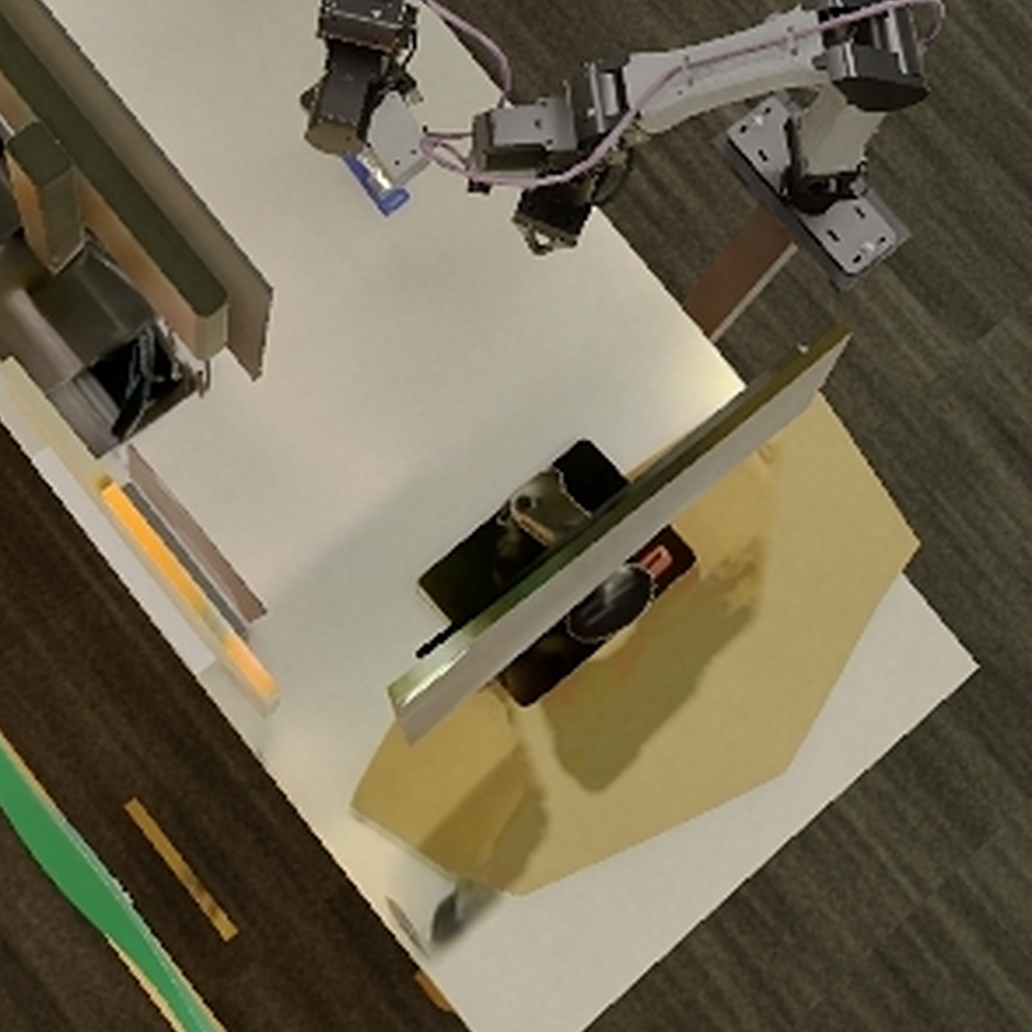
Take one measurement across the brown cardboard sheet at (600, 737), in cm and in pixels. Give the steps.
Actual size ≈ 57.8 cm
Edges: (437, 864), (895, 509)
Size in the image = √((895 − 437)² + (864 − 509)²) = 579 px
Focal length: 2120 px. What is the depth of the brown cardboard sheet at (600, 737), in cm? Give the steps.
Distance = focal length × actual size / size in the image = 2120 × 57.8 / 579 = 211.6 cm
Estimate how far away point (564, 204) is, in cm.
201.4
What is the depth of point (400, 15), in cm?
188.7
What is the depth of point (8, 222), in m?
2.118
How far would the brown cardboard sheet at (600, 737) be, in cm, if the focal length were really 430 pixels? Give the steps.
Distance = focal length × actual size / size in the image = 430 × 57.8 / 579 = 42.9 cm
